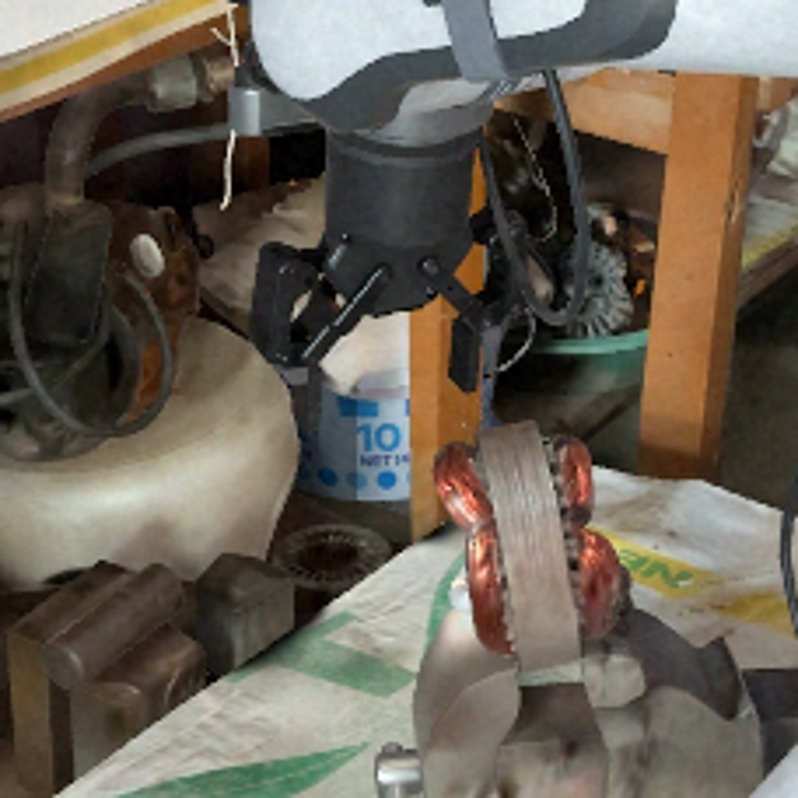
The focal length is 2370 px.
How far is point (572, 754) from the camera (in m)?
1.479
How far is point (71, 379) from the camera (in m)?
1.810
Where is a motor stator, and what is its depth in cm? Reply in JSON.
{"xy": [537, 614], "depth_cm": 139.2}
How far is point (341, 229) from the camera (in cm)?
119.3
